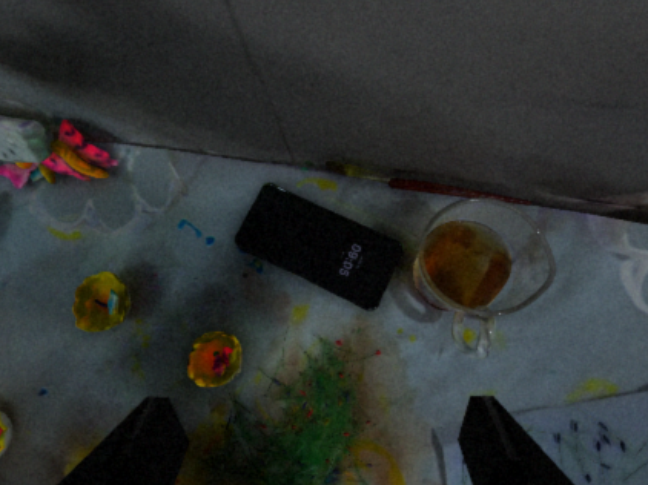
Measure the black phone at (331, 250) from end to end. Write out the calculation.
True span ≈ 16.3 cm
Opposite edges: (249, 211), (390, 279)
Apparent span = √((390 - 249)² + (279 - 211)²) = 157 px
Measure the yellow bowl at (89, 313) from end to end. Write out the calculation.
True span ≈ 6.2 cm
Opposite edges: (72, 308), (130, 295)
Apparent span = √((130 - 72)² + (308 - 295)²) = 59 px
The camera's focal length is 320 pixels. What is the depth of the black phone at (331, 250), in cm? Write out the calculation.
Distance from the camera = focal length · true span / apparent span = 320 · 16.3 / 157 = 33.2 cm
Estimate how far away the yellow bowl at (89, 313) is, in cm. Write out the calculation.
Distance from the camera = focal length · true span / apparent span = 320 · 6.2 / 59 = 33.6 cm
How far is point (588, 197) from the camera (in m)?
0.330
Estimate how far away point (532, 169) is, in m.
0.298
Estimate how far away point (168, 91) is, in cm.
27.3
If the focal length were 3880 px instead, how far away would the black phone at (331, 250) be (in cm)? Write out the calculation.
Distance from the camera = focal length · true span / apparent span = 3880 · 16.3 / 157 = 402.8 cm
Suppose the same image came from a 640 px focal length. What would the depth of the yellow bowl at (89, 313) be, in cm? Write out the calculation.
Distance from the camera = focal length · true span / apparent span = 640 · 6.2 / 59 = 67.3 cm
